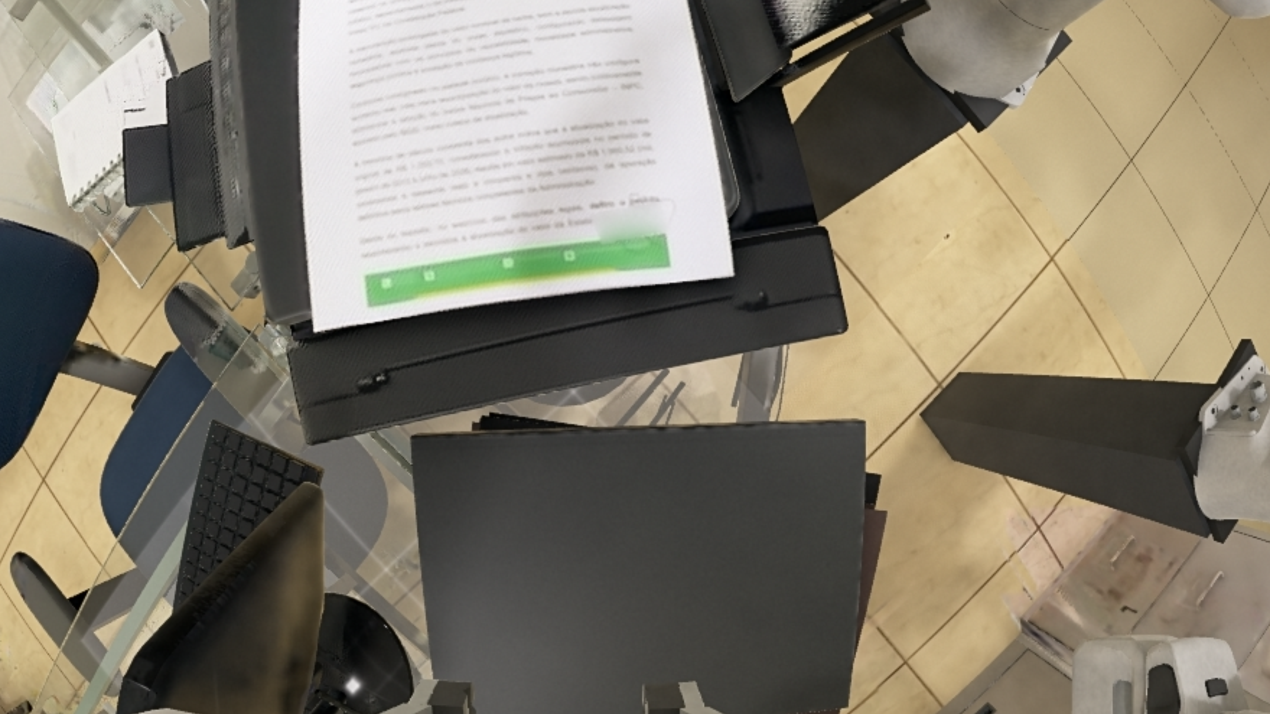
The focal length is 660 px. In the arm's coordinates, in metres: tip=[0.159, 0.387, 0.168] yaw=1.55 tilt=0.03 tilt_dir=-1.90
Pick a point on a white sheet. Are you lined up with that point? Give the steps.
White sheet: pixel (513, 39)
Spot straight below the gripper: (585, 511)
Offset right in the image ≈ -0.035 m
Offset up in the image ≈ 0.265 m
Image right, in the arm's axes = (cos(yaw), sin(yaw)) = (cos(1.55), sin(1.55)) = (0.021, 1.000)
Image up, in the arm's axes = (-sin(yaw), cos(yaw)) = (-1.000, 0.021)
Move = offset right × image right + offset up × image up = -0.035 × (0.021, 1.000) + 0.265 × (-1.000, 0.021) = (-0.266, -0.029) m
Target = tip + move = (0.159, 0.387) + (-0.266, -0.029) = (-0.107, 0.358) m
Distance to move = √((-0.266)² + (-0.029)²) = 0.268 m
Lined up (within 0.02 m)? 0.268 ≥ 0.02, so no
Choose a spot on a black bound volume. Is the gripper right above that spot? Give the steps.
Black bound volume: pixel (715, 535)
Spot straight below the gripper: (585, 511)
Offset right in the image ≈ 0.085 m
Offset up in the image ≈ -0.016 m
Image right, in the arm's axes = (cos(yaw), sin(yaw)) = (cos(1.55), sin(1.55)) = (0.021, 1.000)
Image up, in the arm's axes = (-sin(yaw), cos(yaw)) = (-1.000, 0.021)
Move = offset right × image right + offset up × image up = 0.085 × (0.021, 1.000) + (-0.016) × (-1.000, 0.021) = (0.018, 0.085) m
Target = tip + move = (0.159, 0.387) + (0.018, 0.085) = (0.177, 0.472) m
Distance to move = √(0.018² + 0.085²) = 0.087 m
Lined up (within 0.02 m)? 0.087 ≥ 0.02, so no
